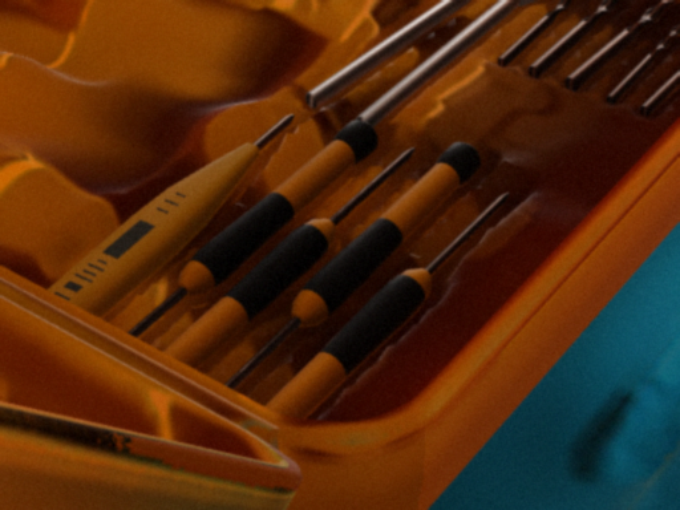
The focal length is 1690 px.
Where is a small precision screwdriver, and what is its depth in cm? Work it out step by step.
Position in the image: (318, 291)
Edges: (337, 254), (365, 282)
Span in the image = sqrt((365 - 337)^2 + (282 - 254)^2) = 40 px
Actual span: about 1.0 cm
Depth = focal length * actual span / span in the image = 1690 * 1.0 / 40 = 42.2 cm
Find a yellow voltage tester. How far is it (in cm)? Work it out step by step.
Position in the image: (89, 287)
Edges: (162, 192), (197, 233)
Span in the image = sqrt((197 - 162)^2 + (233 - 192)^2) = 54 px
Actual span: about 1.5 cm
Depth = focal length * actual span / span in the image = 1690 * 1.5 / 54 = 46.9 cm
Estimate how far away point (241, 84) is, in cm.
52.5
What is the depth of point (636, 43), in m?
0.53
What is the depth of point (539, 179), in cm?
47.7
